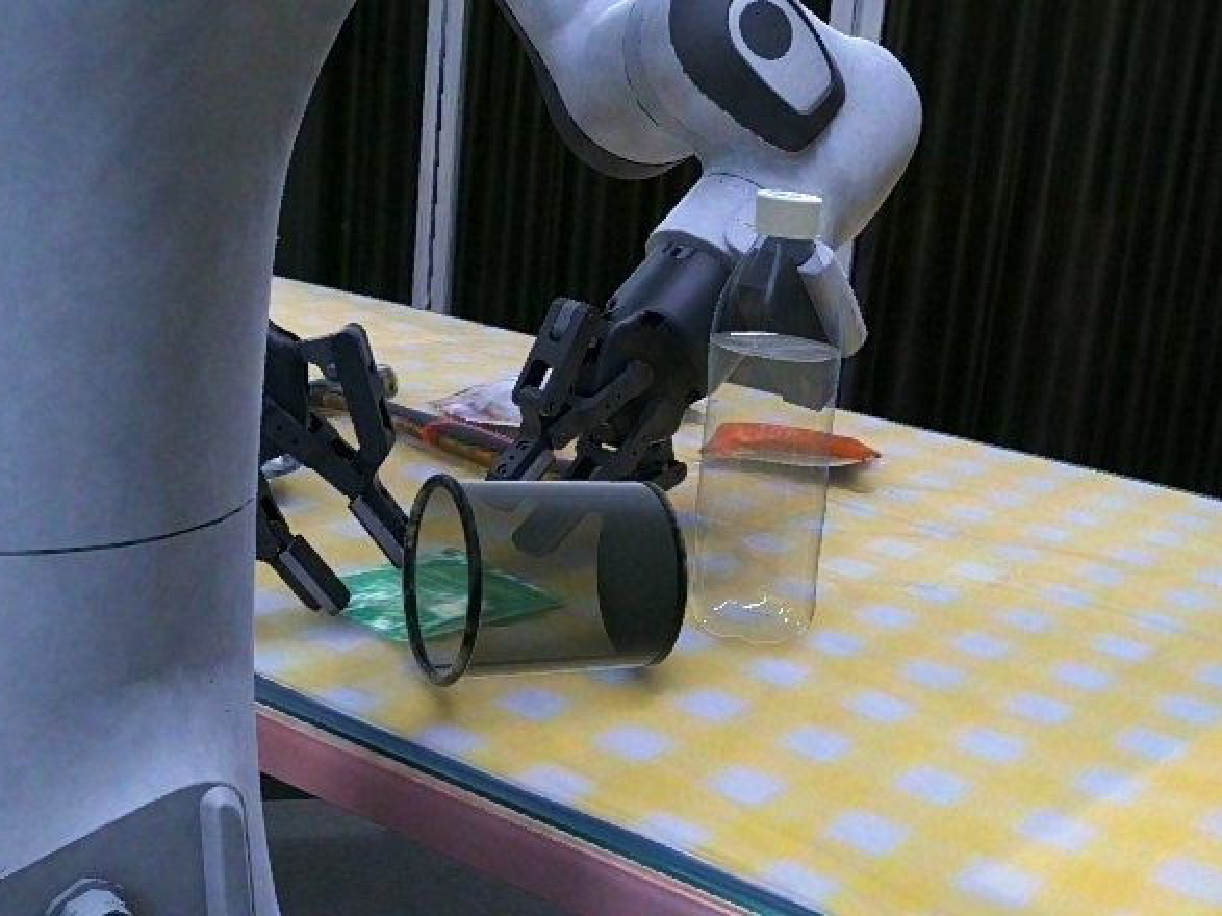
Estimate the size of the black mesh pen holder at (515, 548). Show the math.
Physical size ≈ 12.8 cm
Edge pixels: (402, 579), (689, 579)
Apparent size = 689 - 402 = 287 px
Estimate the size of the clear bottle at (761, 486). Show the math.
Physical size ≈ 18.8 cm
Edge pixels: (746, 640), (786, 237)
Apparent size = sqrt((786 - 746)^2 + (640 - 237)^2) = 405 px
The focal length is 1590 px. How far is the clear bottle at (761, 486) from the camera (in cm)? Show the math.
Depth = focal length * physical size / apparent size = 1590 * 18.8 / 405 = 73.8 cm
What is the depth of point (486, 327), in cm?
145.0
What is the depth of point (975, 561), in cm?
92.4
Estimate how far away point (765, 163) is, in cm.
85.6
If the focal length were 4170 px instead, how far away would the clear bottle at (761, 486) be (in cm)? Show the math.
Depth = focal length * physical size / apparent size = 4170 * 18.8 / 405 = 193.6 cm
